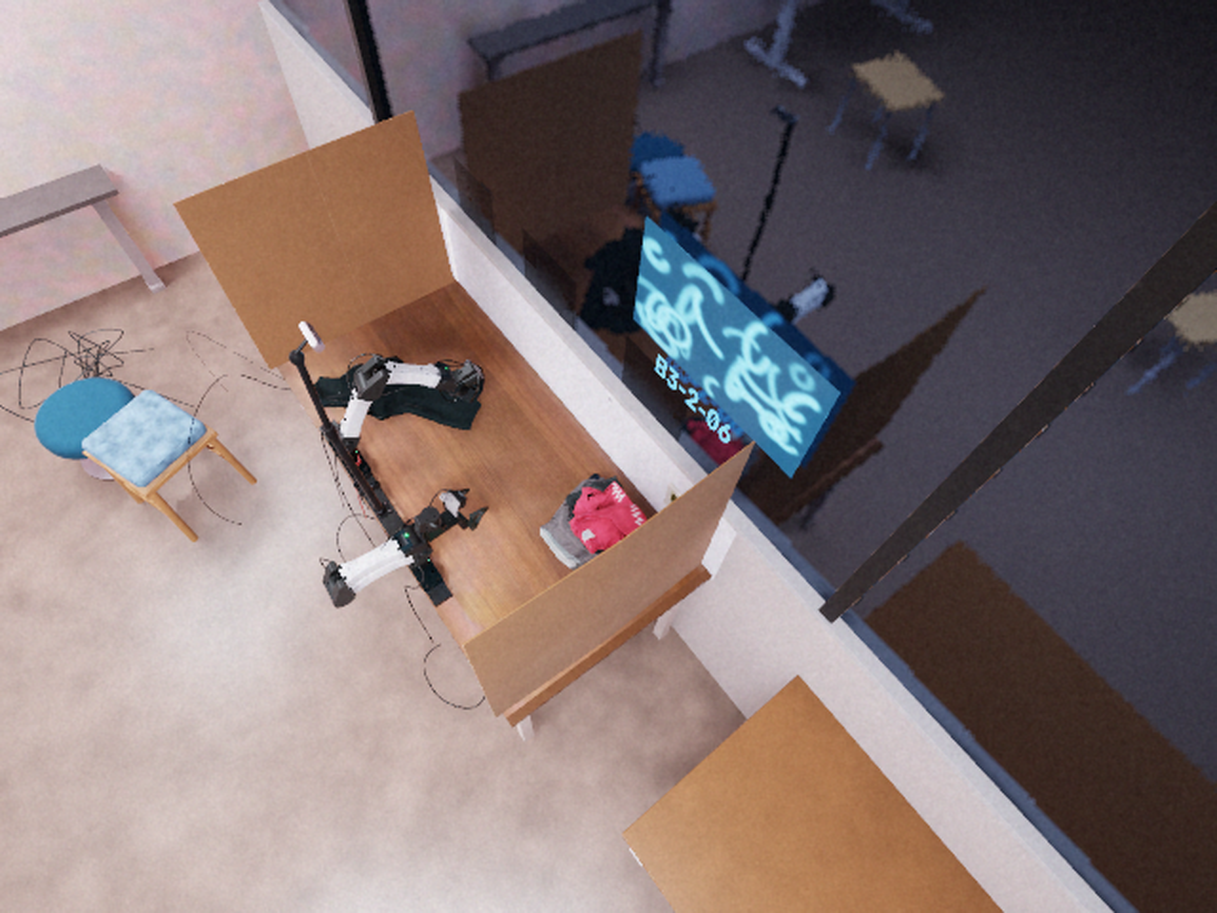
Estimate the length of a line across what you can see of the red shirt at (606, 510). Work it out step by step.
Actual size ≈ 21.9 cm
Opposite edges: (576, 536), (627, 494)
Apparent size = √((627 - 576)² + (536 - 494)²) = 66 px
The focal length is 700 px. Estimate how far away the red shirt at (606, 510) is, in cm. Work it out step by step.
Depth = focal length × actual size / apparent size = 700 × 21.9 / 66 = 232.3 cm
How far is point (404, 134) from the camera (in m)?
2.329
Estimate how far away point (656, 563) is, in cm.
193.0
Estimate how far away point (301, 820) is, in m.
2.561
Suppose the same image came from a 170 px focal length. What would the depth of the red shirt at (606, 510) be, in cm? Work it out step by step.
Depth = focal length × actual size / apparent size = 170 × 21.9 / 66 = 56.4 cm
